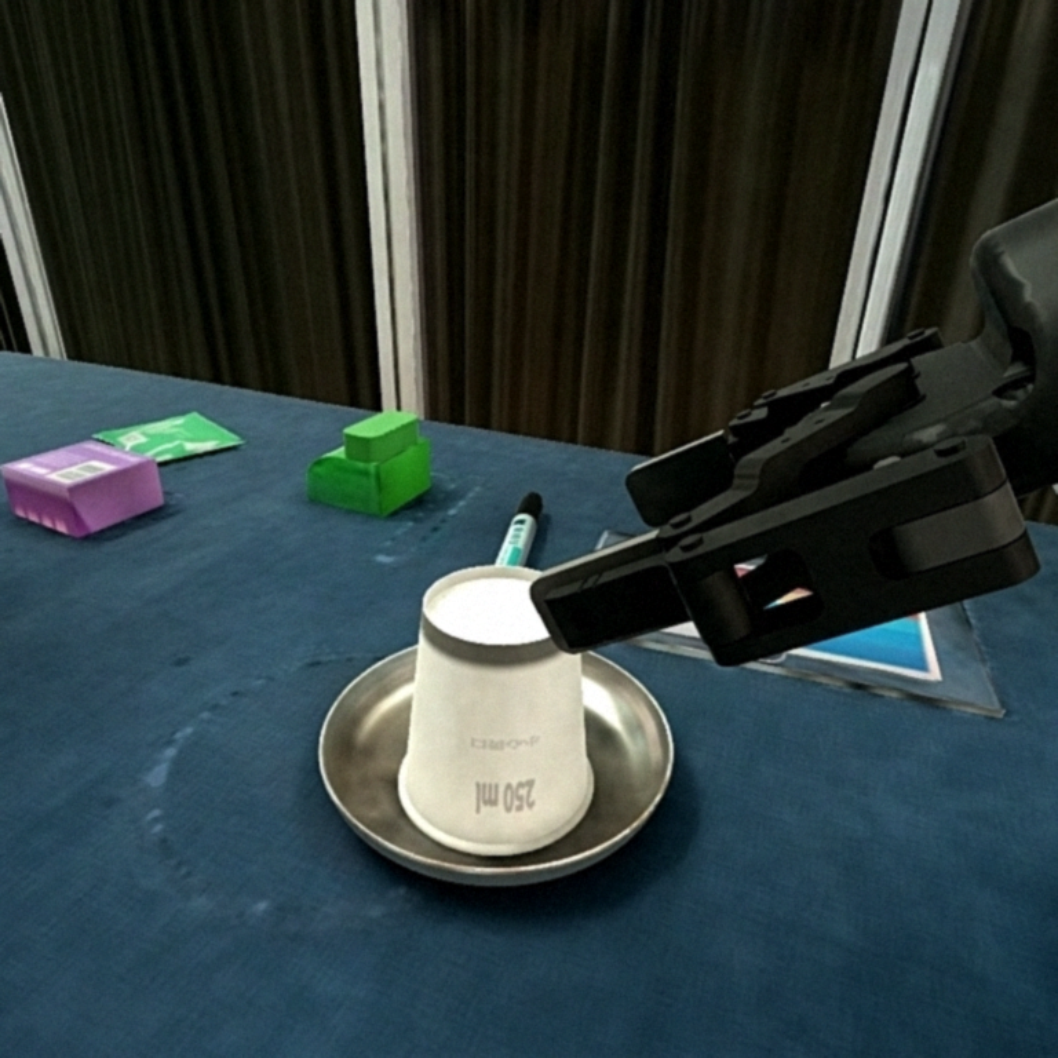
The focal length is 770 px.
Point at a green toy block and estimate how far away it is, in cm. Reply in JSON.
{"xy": [380, 469], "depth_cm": 50.5}
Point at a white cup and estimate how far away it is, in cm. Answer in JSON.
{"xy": [513, 740], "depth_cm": 25.1}
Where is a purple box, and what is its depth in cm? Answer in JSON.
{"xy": [75, 474], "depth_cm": 47.9}
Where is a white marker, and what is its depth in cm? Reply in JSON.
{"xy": [525, 525], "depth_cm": 47.8}
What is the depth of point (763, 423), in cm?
23.6
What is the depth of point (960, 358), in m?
0.189
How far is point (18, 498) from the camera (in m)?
0.491
